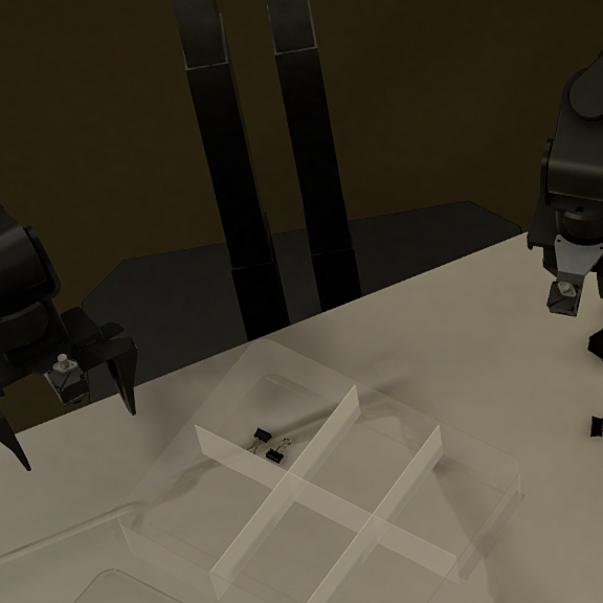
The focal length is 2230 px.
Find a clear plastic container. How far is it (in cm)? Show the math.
Location: (421, 521)
Endpoints: (174, 436), (468, 577)
Size in the image = √((468 − 174)² + (577 − 436)²) = 326 px
Actual size ≈ 32.0 cm
Depth = focal length × actual size ÷ size in the image = 2230 × 32.0 ÷ 326 = 218.9 cm
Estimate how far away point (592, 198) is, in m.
1.992
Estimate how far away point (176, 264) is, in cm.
304.6
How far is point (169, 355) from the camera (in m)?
2.951
